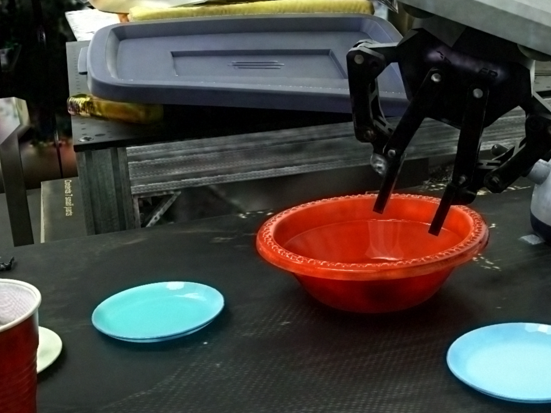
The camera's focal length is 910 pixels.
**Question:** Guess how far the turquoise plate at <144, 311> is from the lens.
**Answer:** 697 mm

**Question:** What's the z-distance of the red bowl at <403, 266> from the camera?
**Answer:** 620 mm

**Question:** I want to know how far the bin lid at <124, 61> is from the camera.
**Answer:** 989 mm

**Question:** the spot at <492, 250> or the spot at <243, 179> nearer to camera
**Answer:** the spot at <492, 250>

